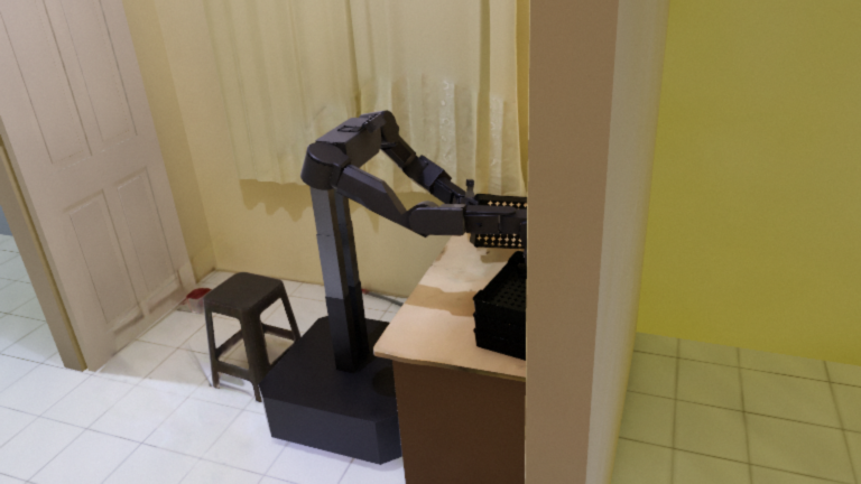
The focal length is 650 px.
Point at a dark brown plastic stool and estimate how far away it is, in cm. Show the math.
Location: (249, 291)
Endpoints: (207, 342), (299, 331)
Apparent span = sqrt((299 - 207)**2 + (342 - 331)**2) = 93 px
Real span ~ 39.8 cm
Depth = focal length * real span / apparent span = 650 * 39.8 / 93 = 278.2 cm
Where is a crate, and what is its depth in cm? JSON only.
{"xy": [483, 301], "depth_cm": 185.9}
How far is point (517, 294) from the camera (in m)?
1.99
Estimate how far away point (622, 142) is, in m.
1.16
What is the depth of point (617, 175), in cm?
112.9
